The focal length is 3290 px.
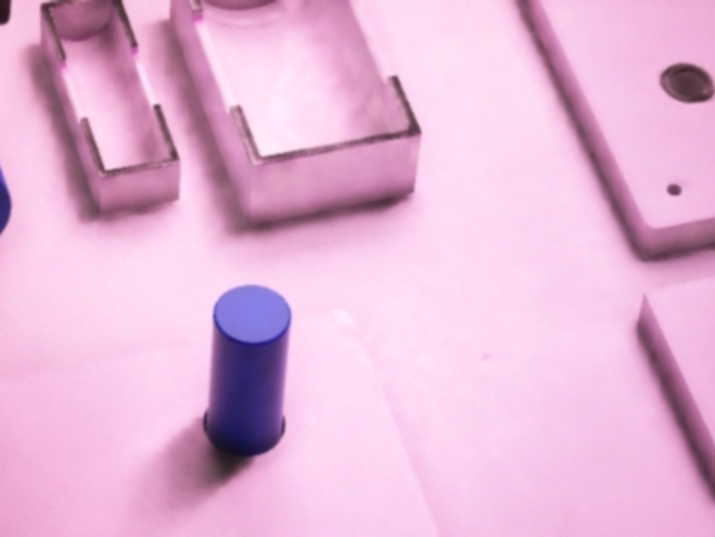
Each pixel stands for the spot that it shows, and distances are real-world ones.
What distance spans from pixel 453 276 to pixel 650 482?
0.222 feet

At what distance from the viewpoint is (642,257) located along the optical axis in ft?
2.42

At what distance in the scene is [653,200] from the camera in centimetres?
73.6

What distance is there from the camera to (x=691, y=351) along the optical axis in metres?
0.71

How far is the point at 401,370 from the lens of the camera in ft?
2.33

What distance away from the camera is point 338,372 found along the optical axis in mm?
693

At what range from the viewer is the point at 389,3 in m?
0.78

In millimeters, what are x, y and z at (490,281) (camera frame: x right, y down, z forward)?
(30, 3, 729)

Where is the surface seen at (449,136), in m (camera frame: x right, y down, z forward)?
(0.021, -0.030, 0.756)

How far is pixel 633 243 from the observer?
0.74 metres

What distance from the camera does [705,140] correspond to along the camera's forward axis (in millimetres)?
748

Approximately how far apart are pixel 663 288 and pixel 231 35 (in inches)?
4.84

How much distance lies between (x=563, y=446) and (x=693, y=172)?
0.08 m

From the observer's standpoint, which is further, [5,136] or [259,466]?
[5,136]

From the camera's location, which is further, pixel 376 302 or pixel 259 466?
pixel 376 302

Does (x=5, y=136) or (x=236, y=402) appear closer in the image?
(x=236, y=402)

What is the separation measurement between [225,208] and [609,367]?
0.09 m

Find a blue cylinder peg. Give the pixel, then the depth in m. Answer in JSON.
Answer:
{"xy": [233, 421], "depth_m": 0.670}
